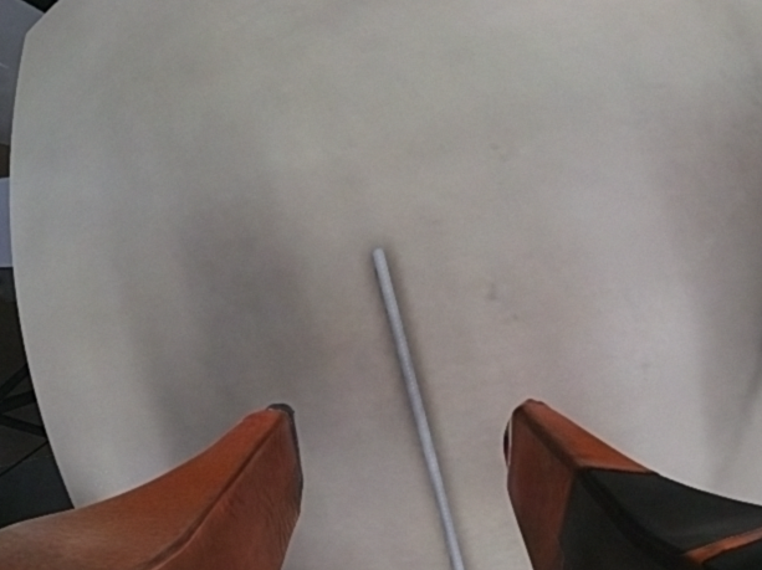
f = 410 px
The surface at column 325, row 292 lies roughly 122 mm from the fingertips.
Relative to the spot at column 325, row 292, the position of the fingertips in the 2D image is lower.
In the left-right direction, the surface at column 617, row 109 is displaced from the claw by 106 mm right.
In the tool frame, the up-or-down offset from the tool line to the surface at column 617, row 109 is 101 mm up.
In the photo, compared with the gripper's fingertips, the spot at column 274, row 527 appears lower.
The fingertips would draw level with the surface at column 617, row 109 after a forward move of 108 mm.
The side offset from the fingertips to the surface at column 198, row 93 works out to 123 mm left.
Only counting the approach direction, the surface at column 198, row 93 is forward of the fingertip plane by 157 mm.
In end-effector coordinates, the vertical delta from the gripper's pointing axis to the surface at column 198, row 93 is 121 mm up.
